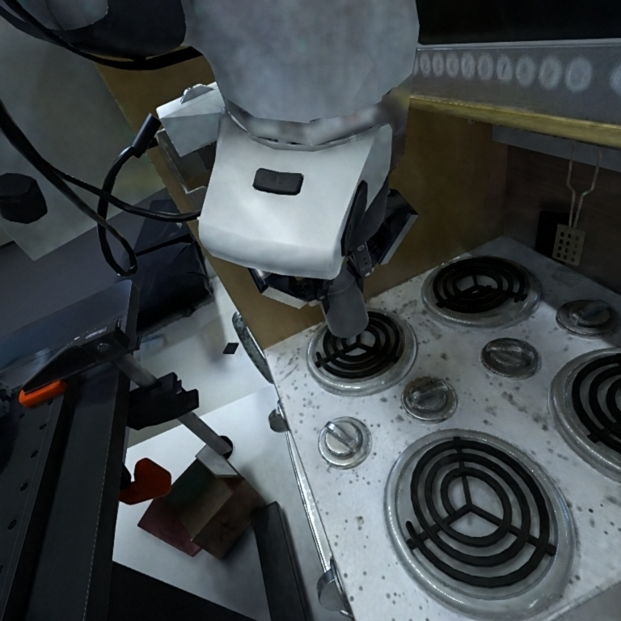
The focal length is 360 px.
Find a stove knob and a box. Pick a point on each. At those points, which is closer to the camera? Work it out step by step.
Stove knob: pixel (597, 315), depth ≈ 36.3 cm
Box: pixel (205, 511), depth ≈ 79.3 cm
Comparison: 36.3 < 79.3
Answer: stove knob
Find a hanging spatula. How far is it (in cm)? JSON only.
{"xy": [572, 240], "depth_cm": 34.1}
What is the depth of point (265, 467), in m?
0.980
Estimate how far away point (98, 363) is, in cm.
30.0
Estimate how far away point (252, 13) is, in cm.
10.7
